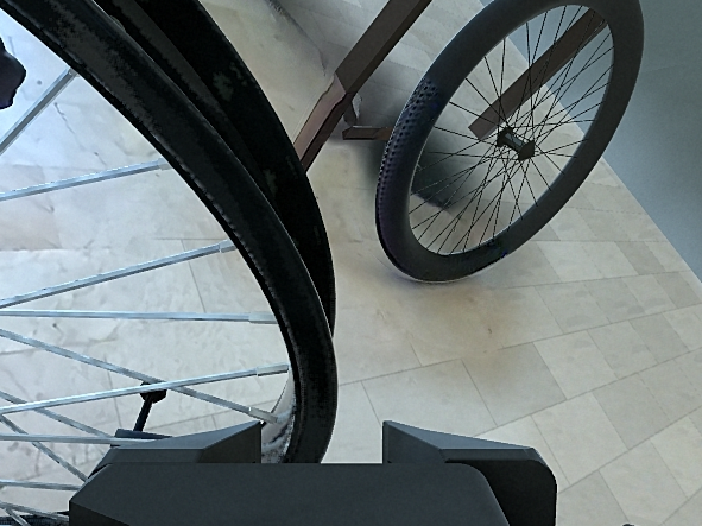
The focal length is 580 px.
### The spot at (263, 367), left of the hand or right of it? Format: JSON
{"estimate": "left"}

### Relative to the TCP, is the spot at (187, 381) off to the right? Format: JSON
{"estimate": false}

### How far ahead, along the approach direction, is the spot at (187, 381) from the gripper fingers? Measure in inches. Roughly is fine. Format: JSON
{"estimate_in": 1}

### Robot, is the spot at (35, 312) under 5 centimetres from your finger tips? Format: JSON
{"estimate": false}

